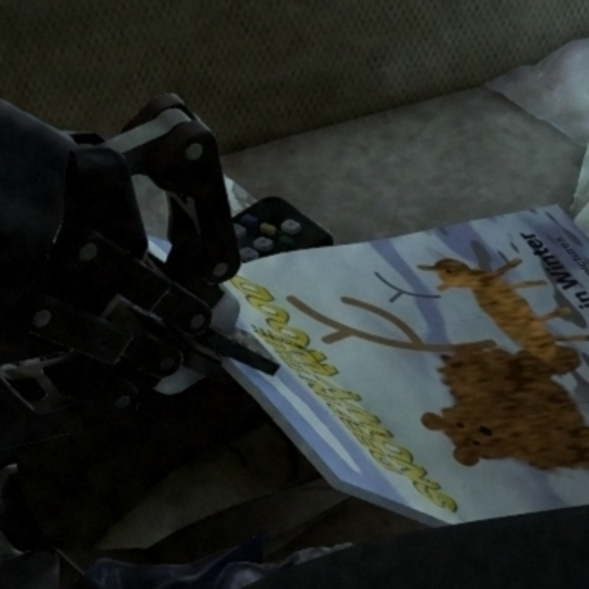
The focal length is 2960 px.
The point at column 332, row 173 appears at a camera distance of 120.4 cm.
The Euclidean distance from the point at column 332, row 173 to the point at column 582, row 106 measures 11.3 cm.
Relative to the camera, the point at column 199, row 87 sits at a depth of 118.8 cm.
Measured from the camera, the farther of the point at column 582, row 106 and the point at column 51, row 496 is the point at column 582, row 106.
